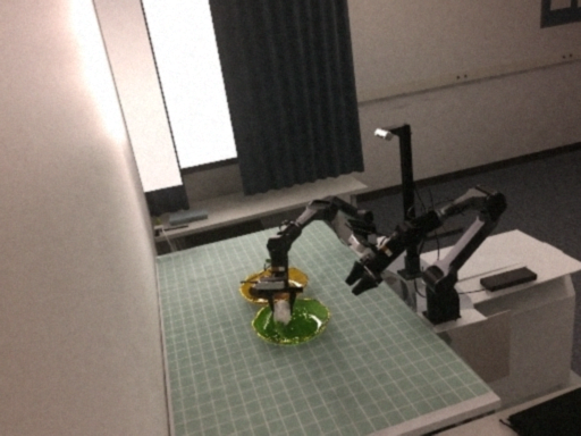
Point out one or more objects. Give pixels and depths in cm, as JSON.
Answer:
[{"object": "white radish", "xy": [284, 309], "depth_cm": 165.7}]

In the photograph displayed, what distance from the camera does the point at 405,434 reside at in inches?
47.89

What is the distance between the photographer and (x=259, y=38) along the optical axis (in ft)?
8.905

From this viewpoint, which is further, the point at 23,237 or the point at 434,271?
the point at 434,271

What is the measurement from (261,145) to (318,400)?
71.17 inches

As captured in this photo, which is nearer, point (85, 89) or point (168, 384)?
point (85, 89)

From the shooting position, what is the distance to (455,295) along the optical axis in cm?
156.5

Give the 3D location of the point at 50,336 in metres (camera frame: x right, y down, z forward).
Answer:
(-0.246, 0.122, 0.531)

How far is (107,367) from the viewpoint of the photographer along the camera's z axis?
774 mm

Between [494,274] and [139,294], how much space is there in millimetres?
1262

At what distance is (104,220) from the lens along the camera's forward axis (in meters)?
1.112

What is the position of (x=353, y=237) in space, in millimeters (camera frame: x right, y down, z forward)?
(184, 58, 1511)

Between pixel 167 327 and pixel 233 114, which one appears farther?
pixel 233 114

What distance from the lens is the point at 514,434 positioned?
119.8 cm

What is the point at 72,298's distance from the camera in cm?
66.0

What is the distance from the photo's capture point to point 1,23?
63.7 centimetres

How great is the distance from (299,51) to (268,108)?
340mm

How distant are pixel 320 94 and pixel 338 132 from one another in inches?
9.46
